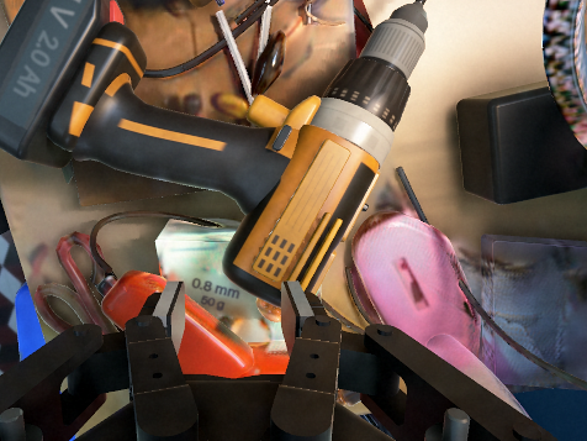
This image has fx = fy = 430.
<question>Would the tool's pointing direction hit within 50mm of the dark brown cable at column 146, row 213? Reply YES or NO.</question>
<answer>NO</answer>
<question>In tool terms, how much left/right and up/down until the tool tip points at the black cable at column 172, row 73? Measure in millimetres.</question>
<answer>40 to the left; 107 up</answer>
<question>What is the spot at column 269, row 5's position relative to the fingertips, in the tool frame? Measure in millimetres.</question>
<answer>23 to the right; 147 up; 122 forward</answer>
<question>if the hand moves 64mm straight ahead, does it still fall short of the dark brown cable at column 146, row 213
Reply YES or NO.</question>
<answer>YES</answer>
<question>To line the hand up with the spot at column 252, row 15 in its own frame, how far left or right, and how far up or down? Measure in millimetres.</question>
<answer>12 to the right; 142 up</answer>
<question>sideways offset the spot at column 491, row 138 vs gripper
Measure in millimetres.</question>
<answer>164 to the right</answer>
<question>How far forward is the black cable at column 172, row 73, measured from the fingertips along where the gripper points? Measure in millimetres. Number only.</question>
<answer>125</answer>
